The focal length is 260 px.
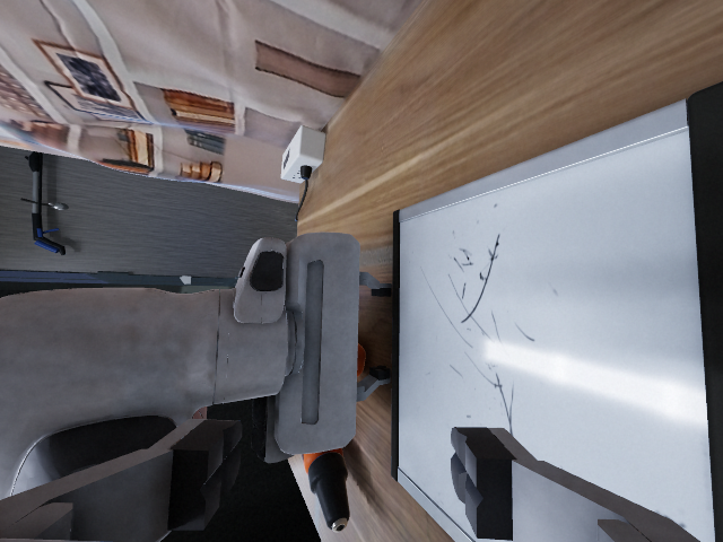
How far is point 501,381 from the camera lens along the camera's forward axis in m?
0.173

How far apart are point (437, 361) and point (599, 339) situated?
11.4 centimetres

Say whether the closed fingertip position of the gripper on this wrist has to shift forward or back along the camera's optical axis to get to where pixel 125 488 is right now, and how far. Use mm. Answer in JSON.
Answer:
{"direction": "back", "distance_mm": 26}

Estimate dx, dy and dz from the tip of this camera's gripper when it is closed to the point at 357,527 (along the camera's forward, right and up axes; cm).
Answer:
(25.1, 0.0, -27.6)

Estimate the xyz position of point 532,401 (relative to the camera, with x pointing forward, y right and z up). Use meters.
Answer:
(0.156, 0.104, -0.079)

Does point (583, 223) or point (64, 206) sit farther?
point (64, 206)

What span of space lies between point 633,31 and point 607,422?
199 mm

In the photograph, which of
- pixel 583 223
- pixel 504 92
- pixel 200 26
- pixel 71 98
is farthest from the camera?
pixel 71 98

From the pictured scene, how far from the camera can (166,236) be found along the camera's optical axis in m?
1.486

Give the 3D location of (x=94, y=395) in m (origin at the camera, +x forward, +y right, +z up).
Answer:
(0.140, -0.146, -0.068)

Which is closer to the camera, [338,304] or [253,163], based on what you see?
[338,304]

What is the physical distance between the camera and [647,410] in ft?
0.378

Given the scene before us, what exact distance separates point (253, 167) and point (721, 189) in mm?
761

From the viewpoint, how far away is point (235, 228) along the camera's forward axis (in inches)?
65.67

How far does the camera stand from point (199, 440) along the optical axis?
0.211 feet

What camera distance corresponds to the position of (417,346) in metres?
0.243

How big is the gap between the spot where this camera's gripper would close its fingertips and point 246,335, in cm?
12.5

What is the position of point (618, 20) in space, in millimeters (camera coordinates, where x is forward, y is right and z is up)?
(138, 138, 134)

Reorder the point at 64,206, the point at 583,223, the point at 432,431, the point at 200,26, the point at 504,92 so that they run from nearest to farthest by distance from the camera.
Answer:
the point at 583,223, the point at 504,92, the point at 432,431, the point at 200,26, the point at 64,206

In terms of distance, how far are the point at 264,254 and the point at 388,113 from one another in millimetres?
248

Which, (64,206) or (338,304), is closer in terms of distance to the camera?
(338,304)

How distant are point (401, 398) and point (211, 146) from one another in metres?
0.699

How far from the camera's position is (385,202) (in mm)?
316

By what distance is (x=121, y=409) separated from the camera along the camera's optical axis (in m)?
0.149

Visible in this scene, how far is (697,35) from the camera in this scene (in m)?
0.114

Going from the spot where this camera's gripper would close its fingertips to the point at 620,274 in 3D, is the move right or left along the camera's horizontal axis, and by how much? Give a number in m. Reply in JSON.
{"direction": "right", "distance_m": 0.130}

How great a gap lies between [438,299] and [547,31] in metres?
0.197
